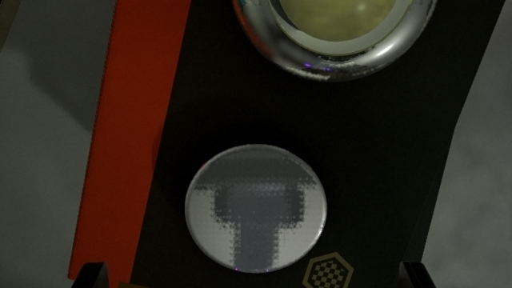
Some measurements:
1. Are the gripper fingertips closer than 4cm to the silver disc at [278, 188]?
no
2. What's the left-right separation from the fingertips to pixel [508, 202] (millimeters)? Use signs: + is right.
183
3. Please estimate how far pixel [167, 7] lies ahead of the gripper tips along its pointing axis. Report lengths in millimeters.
87
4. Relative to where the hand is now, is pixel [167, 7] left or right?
left
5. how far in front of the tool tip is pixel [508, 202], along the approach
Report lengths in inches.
8.6
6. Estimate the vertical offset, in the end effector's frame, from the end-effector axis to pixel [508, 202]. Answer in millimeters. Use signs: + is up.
-80
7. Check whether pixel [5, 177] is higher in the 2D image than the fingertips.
yes
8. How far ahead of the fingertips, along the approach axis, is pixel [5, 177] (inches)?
8.5
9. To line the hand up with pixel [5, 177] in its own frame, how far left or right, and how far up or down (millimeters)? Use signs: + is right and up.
[-177, -60]
